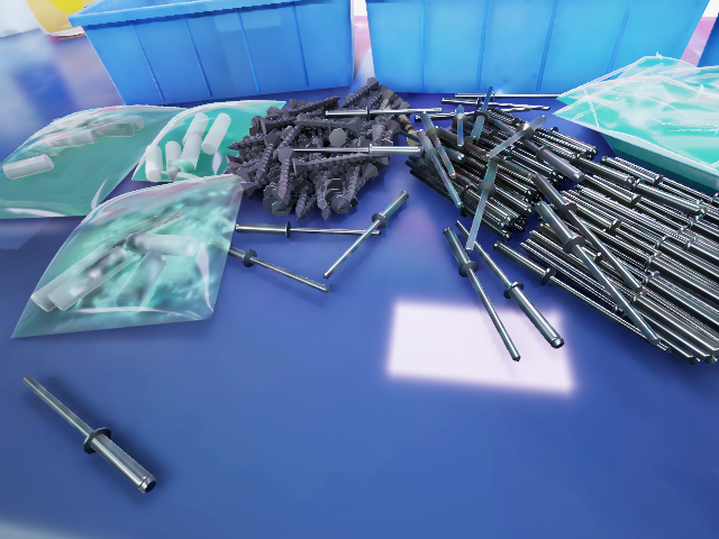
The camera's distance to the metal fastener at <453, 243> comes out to 11.7 centimeters.
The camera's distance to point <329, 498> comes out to 7.6 centimeters.
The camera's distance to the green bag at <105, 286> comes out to 10.9 centimeters.
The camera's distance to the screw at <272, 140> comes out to 15.2 centimeters.
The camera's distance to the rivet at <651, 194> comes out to 11.4 centimeters.
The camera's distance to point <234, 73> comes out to 21.4 centimeters.
